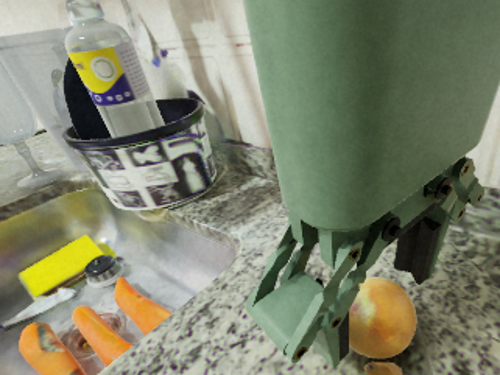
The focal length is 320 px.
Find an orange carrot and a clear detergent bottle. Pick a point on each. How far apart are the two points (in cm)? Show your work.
Orange carrot: pixel (55, 358), depth ≈ 35.1 cm
Clear detergent bottle: pixel (111, 45), depth ≈ 30.8 cm
Difference across the image ≈ 32.8 cm
Depth difference = 35.1 - 30.8 = 4.3 cm
Distance = √(difference across the image² + depth difference²) = √(32.8² + 4.3²) = 33.1 cm
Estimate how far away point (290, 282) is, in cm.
14.6
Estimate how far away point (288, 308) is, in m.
0.136
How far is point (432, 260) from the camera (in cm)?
20.1
